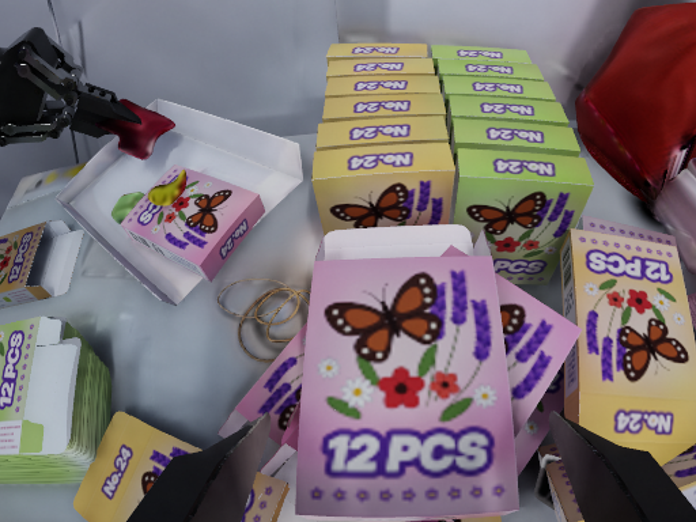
**Should the gripper go up or down in the onboard camera view so it's aimed squarely at the point at (384, 7)?**
Up

**Need the vertical delta between the gripper's pointing axis and the upright yellow box near (358, 68) in tool coordinates.**
Up: 5.3 inches

**How much more must the gripper move forward for its fingers to be level with the open light purple box near (435, 366)?**
0.8 inches

**How far forward along the approach axis does the upright yellow box near (358, 68) sit relative to the gripper's fingertips?**
6.3 inches

**Lateral offset direction of the upright yellow box near (358, 68) relative to the TCP: left or right?**
Left

**how much distance between gripper fingers and the point at (264, 215)**
8.6 inches

**Along the line the hand is pointing, how far ahead of the fingertips does the red bag near (640, 125) lie?**
6.7 inches

**Is the red bag near (640, 125) leftward or rightward of the gripper?**
Right

